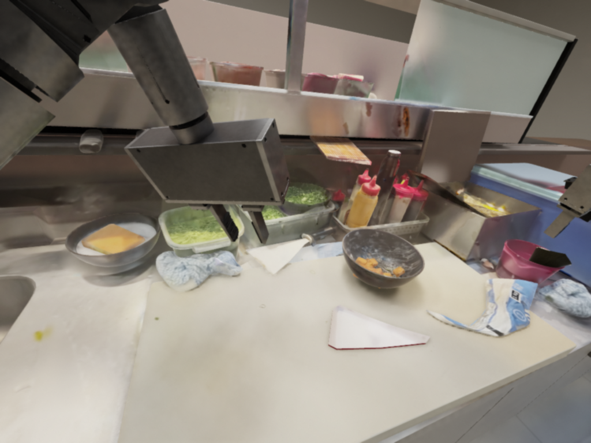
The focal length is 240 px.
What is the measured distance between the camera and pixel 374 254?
1.976 ft

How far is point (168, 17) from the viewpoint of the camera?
0.190 metres

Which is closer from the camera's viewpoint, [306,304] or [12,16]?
[12,16]

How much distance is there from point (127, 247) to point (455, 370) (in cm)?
65.6

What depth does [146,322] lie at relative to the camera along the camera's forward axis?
403 millimetres

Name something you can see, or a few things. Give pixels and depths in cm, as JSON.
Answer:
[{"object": "blue cleaning cloth", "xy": [179, 276], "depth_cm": 47.7}, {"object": "orange sponge", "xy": [107, 244], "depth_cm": 52.4}, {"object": "dark mixing bowl", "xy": [388, 244], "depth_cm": 59.7}]

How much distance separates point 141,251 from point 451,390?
0.616 m

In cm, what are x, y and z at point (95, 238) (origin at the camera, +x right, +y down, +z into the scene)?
(-43.6, 3.7, 53.3)

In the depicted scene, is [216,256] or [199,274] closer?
[199,274]

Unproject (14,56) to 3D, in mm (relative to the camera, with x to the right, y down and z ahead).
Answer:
(-124, -73, 108)

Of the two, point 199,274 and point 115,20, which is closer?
point 115,20

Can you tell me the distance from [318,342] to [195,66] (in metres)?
0.615

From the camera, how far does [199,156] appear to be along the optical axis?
0.250 metres

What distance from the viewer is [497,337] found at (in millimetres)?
444

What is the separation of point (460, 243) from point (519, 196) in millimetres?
265

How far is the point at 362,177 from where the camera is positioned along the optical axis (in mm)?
638

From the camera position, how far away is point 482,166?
0.850m

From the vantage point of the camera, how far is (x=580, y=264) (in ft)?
2.146
